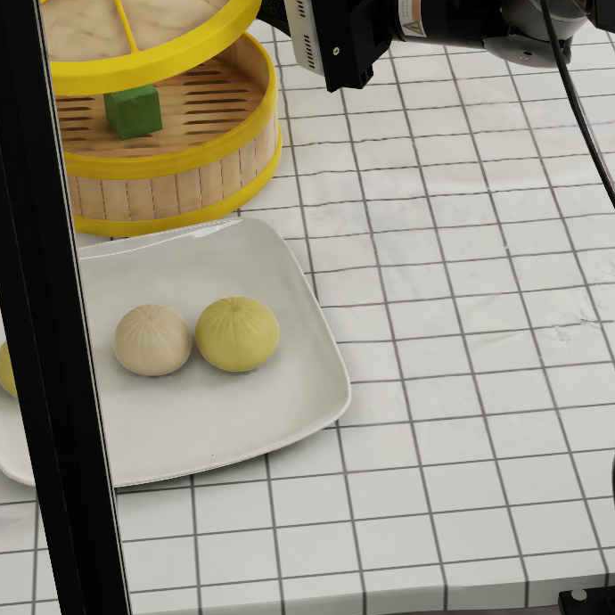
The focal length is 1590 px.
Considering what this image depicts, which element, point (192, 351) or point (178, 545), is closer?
point (178, 545)

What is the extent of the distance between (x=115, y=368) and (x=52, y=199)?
0.493 m

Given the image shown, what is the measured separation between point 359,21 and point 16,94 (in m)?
0.550

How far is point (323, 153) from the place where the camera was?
1.249 metres

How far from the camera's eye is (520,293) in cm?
111.7

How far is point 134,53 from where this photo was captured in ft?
3.595

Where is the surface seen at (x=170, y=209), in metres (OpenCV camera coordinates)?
(-0.100, -0.071, 1.165)

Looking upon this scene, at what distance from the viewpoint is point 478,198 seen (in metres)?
1.201

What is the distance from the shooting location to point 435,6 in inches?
41.86

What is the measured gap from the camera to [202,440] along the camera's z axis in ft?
3.295

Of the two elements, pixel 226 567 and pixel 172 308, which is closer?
pixel 226 567

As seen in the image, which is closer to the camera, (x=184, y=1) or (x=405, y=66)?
(x=184, y=1)

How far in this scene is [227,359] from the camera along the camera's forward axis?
1.035 metres

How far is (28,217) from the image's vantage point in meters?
0.583

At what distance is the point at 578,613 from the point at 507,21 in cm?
38.0

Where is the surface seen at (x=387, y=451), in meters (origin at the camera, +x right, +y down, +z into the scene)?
(0.050, 0.091, 1.002)

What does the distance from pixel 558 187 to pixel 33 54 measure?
732 mm

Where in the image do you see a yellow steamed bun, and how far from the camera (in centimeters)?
(226, 323), 103.5 centimeters
